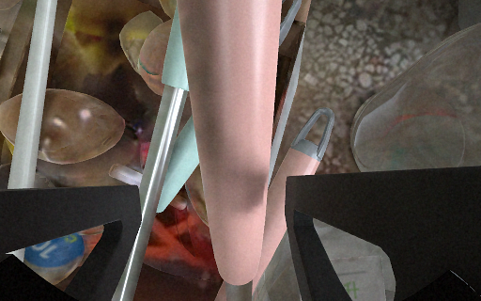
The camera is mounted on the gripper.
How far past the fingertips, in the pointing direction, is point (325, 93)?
0.350 meters
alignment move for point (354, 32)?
0.195 meters to the right, then 0.113 meters up
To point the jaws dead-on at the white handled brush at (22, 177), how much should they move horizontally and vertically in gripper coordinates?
0.170 meters to the left, then 0.037 meters down
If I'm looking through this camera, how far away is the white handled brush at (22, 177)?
0.219 meters
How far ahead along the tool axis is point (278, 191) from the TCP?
0.098 meters
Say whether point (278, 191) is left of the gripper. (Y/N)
N
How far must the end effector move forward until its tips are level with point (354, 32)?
0.381 meters
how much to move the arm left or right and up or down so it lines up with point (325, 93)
0.146 meters to the right, then 0.017 meters up
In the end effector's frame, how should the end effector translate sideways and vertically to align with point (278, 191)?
0.038 meters to the right, then 0.040 meters down
